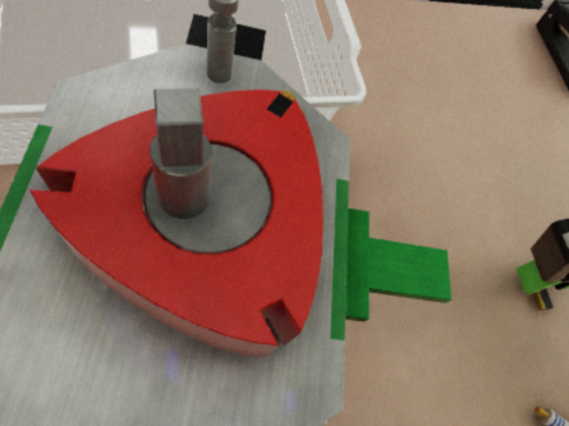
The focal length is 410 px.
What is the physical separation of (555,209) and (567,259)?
0.180 m

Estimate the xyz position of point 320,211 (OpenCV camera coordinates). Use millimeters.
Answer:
(11, 0, 122)

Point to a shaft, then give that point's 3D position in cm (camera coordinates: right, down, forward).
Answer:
(206,209), at (-2.2, -0.1, 11.7)

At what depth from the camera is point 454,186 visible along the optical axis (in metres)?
0.386

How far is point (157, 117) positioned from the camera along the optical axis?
8.1 centimetres

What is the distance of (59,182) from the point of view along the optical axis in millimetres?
119

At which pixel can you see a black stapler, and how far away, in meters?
[554, 21], 0.496 meters

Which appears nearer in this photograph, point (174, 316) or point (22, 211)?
point (174, 316)

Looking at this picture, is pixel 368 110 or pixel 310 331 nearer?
pixel 310 331

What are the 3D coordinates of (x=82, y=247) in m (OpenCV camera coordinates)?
(-0.051, 0.009, 0.105)

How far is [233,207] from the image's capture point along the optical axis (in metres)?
0.119

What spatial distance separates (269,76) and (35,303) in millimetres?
119

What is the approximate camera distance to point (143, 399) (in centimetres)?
11.4

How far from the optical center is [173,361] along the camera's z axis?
0.119 meters

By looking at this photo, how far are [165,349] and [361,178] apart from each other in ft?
0.916

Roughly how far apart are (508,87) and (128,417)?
1.632 ft

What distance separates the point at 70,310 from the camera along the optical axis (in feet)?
0.396

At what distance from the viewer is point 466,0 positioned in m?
1.173

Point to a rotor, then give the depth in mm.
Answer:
(108,207), 111 mm
